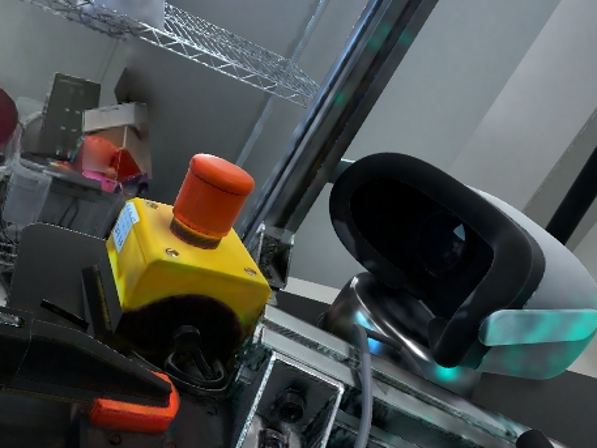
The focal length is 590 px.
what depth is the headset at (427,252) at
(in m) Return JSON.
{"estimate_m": 0.454}

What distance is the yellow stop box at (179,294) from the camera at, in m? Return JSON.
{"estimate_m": 0.303}

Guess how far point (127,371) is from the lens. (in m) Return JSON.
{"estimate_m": 0.251}

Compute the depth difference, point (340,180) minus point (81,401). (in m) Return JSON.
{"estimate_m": 0.185}

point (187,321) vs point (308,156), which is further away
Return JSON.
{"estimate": "point (308,156)"}

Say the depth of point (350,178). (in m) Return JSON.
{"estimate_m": 0.426}

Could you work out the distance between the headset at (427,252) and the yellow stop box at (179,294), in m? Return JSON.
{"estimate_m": 0.219}

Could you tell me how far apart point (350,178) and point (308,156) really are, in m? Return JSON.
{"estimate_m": 0.039}

